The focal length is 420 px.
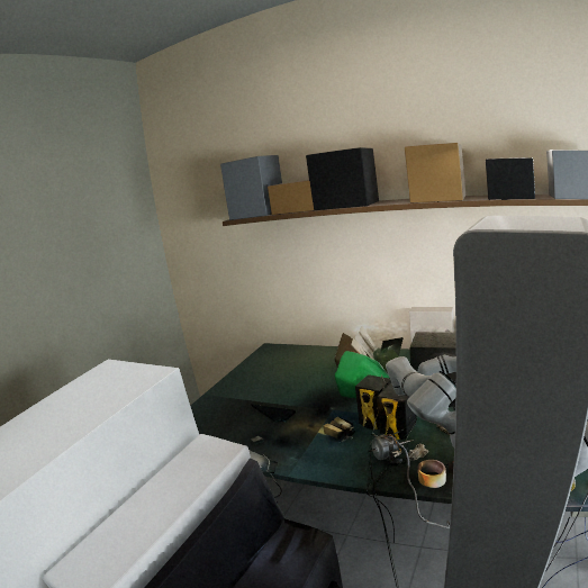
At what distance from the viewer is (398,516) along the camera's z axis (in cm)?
202.5

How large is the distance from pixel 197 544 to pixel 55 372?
1.417 m

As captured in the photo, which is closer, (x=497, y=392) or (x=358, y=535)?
(x=497, y=392)

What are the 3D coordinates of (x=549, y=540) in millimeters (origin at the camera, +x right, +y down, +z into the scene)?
(479, 466, 605)

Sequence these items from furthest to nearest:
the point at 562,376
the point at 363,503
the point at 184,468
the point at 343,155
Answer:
the point at 363,503 > the point at 343,155 > the point at 184,468 > the point at 562,376

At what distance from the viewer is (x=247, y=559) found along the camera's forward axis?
3.692 ft

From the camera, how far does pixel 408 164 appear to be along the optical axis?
165.3 centimetres

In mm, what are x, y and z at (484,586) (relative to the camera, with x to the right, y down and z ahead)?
(418, 657, 726)

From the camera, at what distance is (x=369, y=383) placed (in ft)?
5.112

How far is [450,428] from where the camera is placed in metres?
0.920

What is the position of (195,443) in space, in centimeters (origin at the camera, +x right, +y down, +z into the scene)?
(-34.2, 50.3, 135.6)

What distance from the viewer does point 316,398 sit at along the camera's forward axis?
184.3cm

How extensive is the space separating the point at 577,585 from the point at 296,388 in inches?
65.49

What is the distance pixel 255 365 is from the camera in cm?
227.6

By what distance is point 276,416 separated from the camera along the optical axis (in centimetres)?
172.3

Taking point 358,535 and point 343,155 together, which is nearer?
point 343,155

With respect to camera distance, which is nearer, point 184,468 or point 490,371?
point 490,371

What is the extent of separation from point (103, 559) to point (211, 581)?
30.6 cm

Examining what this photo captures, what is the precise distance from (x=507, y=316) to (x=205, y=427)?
1473mm

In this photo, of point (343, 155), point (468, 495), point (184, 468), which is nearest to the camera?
point (468, 495)

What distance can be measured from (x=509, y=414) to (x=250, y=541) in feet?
3.005

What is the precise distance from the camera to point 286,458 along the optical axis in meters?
1.461

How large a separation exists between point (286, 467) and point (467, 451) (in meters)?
0.887
